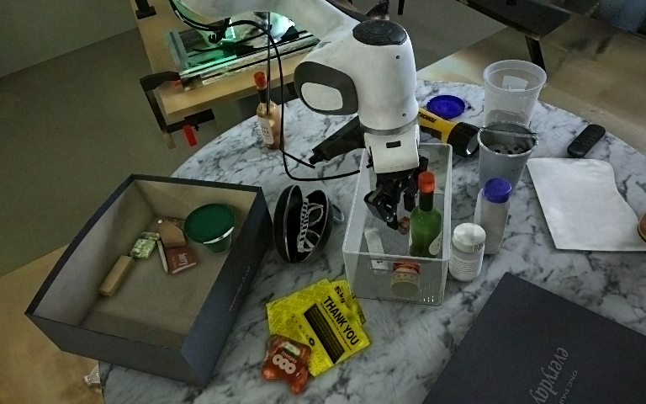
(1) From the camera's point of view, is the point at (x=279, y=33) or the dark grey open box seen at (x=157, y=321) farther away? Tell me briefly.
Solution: The point at (x=279, y=33), by depth.
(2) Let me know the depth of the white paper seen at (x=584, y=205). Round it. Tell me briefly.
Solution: 33 inches from the camera.
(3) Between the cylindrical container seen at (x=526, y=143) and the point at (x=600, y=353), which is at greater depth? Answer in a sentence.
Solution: The cylindrical container seen at (x=526, y=143) is further away.
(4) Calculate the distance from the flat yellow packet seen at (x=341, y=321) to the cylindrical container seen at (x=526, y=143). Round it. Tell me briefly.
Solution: Looks like 18 inches.
